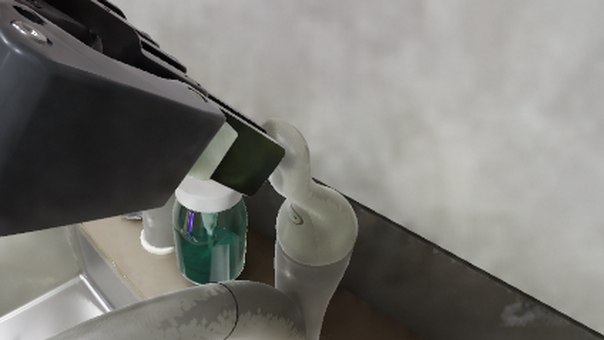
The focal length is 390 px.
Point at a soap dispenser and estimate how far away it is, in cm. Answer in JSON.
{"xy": [210, 248], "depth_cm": 32.3}
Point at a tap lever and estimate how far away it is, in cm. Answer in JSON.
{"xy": [302, 224], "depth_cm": 19.3}
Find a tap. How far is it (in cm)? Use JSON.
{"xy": [319, 282], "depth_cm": 21.8}
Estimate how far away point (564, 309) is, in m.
0.206
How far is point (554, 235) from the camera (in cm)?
20.3
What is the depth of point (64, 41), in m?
0.047
